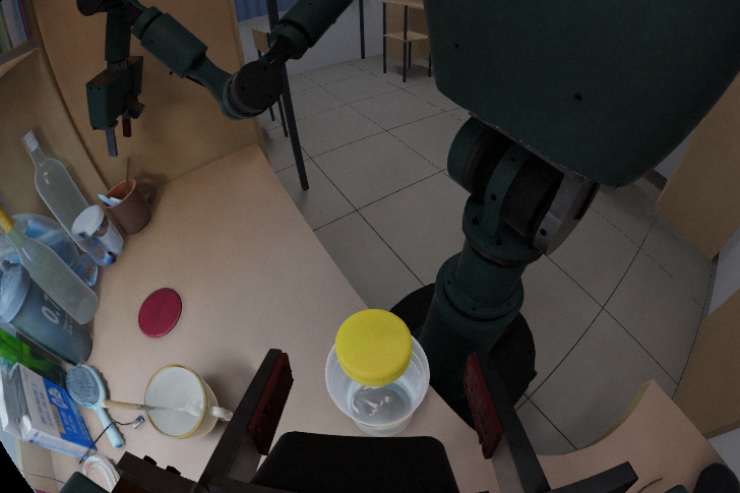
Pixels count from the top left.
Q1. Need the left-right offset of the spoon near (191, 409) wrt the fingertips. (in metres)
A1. 0.238 metres to the left.

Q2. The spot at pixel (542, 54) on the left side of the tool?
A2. Nope.

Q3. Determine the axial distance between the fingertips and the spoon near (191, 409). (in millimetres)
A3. 114 millimetres.

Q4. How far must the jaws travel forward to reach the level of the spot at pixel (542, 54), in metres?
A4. 0.096 metres.

